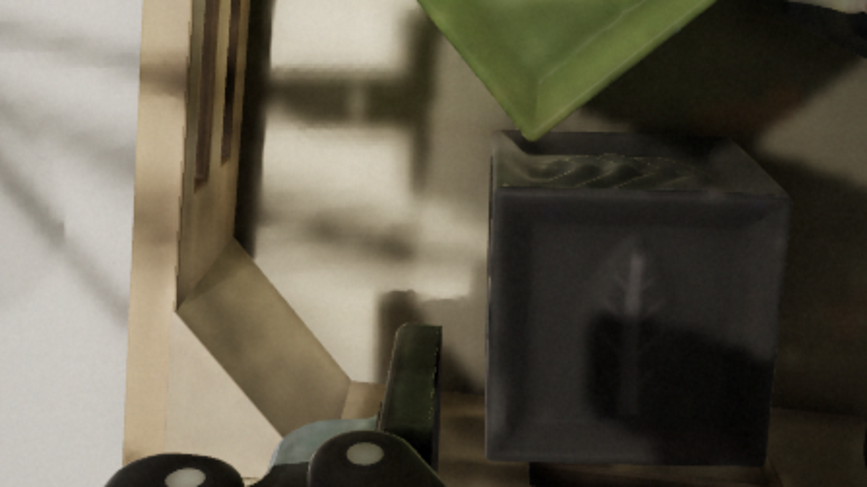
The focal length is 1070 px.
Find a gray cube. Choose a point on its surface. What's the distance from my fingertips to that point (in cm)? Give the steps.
Where the fingertips would meet: pixel (649, 372), depth ≈ 17.3 cm
Gray cube: pixel (637, 259), depth ≈ 19.7 cm
Forward = object depth − fingertip depth = 19.7 − 17.3 = 2.4 cm
Right of the fingertips ≈ 0.1 cm
Down from the fingertips ≈ -1.7 cm
Distance = √(forward² + right² + down²) = √(2.4² + 0.1² + (-1.7)²) = 2.9 cm
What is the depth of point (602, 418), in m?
0.21
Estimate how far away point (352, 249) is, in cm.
24.9
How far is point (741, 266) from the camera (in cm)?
19.9
